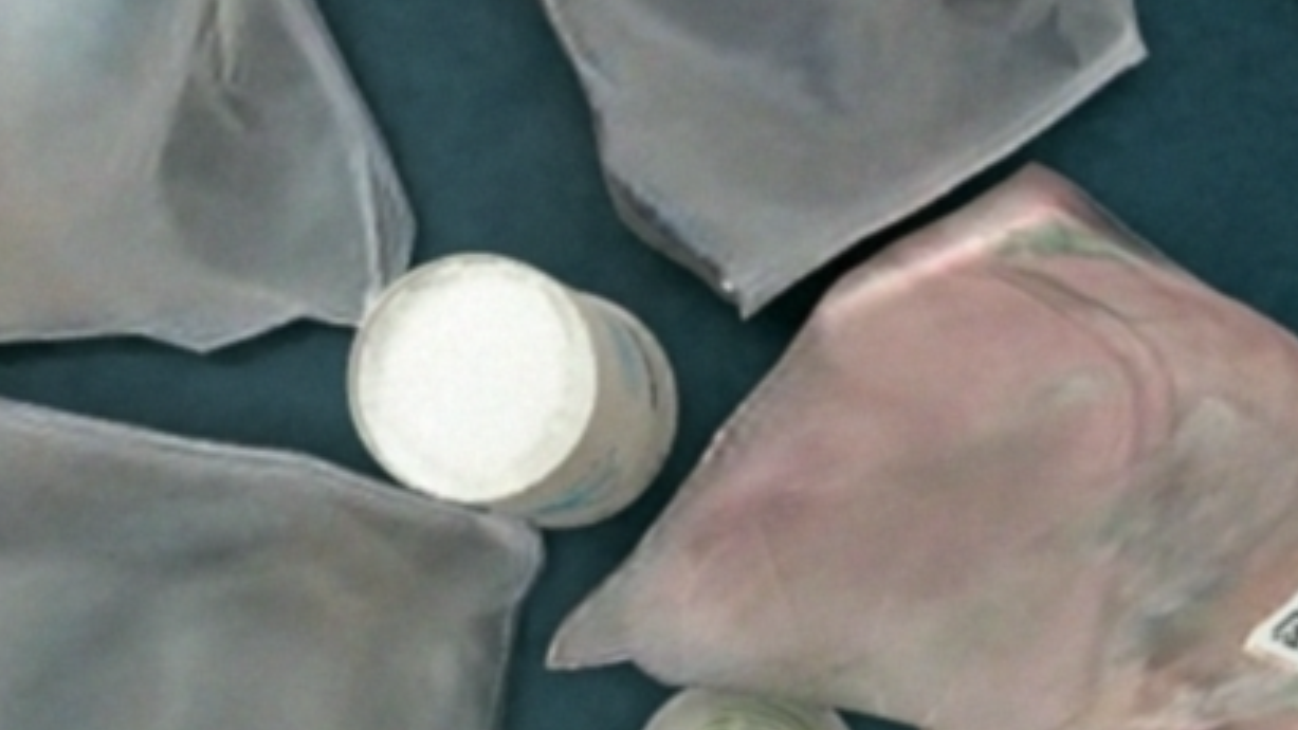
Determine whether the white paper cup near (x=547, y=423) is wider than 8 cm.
No.
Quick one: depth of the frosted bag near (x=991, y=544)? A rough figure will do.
20 cm.
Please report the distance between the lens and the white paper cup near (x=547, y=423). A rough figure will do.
17 cm.
